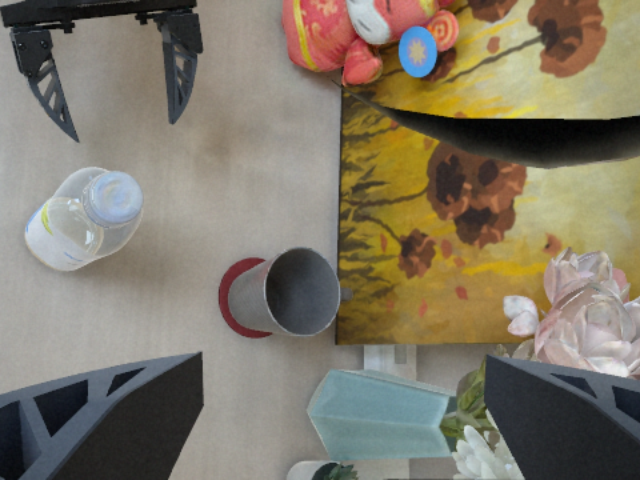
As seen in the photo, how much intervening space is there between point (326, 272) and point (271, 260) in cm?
6.7

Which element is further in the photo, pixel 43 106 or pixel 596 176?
pixel 596 176

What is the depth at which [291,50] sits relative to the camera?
2.507 ft

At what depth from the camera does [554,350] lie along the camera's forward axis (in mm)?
424

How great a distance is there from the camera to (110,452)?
0.086 meters

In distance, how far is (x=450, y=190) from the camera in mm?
682

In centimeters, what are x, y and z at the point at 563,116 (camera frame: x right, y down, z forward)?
(22.5, -11.4, 60.3)

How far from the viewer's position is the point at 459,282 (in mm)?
654

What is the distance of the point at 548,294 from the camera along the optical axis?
1.585 feet

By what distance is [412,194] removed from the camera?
2.351 feet

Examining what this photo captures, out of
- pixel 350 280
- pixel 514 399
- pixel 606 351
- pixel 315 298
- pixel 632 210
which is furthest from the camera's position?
pixel 350 280

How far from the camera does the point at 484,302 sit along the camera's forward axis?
630mm

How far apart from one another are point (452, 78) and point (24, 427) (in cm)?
67.3

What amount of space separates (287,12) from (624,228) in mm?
438

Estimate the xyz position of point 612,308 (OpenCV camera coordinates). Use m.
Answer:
(0.193, 0.045, 0.431)

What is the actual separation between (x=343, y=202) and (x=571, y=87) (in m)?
0.294
